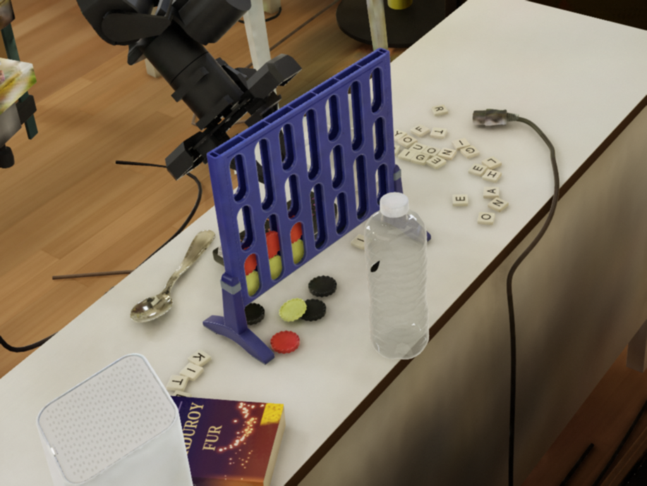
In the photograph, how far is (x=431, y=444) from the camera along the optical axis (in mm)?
1514

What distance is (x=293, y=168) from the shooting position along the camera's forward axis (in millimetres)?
1334

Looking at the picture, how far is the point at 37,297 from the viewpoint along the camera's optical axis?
246.3 centimetres

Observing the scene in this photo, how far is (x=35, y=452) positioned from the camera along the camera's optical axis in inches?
50.67

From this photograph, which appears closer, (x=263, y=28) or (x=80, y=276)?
(x=80, y=276)

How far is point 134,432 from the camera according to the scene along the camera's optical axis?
1014 mm

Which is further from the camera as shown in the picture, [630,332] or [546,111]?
[630,332]

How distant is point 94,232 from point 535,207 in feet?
4.245

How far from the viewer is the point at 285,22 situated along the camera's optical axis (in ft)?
10.698

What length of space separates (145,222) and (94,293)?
0.767 feet

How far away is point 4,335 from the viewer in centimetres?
238.2

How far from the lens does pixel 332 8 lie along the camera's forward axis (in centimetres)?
330.1

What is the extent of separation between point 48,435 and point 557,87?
0.977 meters

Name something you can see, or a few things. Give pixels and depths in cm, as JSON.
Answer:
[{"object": "silver spoon", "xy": [201, 240], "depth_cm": 153.7}, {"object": "blue game board", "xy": [357, 81], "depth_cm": 136.0}, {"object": "dark cord", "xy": [495, 119], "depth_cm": 167.9}, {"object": "clear water bottle", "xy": [405, 335], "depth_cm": 132.2}]

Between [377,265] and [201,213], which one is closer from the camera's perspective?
[377,265]

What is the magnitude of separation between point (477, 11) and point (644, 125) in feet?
1.091

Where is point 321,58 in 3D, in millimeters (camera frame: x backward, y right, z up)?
(-3102, -5, 451)

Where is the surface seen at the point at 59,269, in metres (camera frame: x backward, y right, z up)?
(-2.525, -0.527, -0.053)
